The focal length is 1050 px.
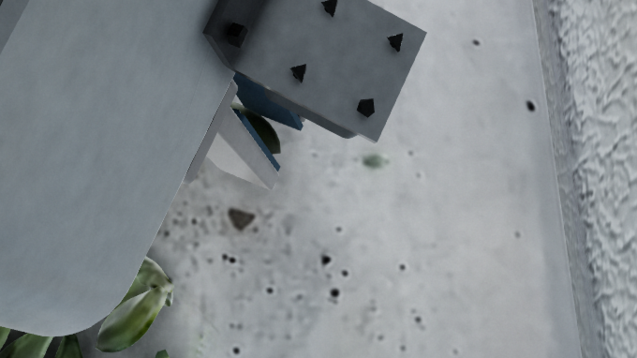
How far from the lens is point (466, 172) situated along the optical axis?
14.72 inches

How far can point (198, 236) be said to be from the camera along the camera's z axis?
358 mm

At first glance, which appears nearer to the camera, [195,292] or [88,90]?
[88,90]

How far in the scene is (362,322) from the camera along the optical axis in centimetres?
35.5

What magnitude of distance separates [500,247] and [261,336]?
0.089 metres

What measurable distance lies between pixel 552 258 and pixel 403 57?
0.542ft

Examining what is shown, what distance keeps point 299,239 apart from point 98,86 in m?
0.193

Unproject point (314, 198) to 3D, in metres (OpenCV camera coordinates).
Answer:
(-0.001, 0.007, 0.366)

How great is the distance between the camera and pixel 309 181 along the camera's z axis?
0.367 m

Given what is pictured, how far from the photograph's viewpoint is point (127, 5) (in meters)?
0.172

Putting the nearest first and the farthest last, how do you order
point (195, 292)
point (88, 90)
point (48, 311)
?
point (88, 90) → point (48, 311) → point (195, 292)

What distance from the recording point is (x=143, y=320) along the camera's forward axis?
1.039 ft

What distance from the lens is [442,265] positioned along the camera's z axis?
363 mm

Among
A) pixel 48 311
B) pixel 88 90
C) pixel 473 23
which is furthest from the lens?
pixel 473 23

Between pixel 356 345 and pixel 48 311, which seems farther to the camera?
pixel 356 345

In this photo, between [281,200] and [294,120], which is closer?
[294,120]

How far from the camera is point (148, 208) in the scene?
8.42 inches

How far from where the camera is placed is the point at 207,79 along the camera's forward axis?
0.217 meters

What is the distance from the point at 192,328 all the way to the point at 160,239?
0.106 feet

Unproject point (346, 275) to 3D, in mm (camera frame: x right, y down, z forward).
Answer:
(9, 33, 359)

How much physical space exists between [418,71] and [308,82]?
0.168 metres

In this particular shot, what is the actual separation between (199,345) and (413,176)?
0.313 ft

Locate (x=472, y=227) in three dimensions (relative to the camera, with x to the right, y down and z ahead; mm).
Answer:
(54, 17, 368)
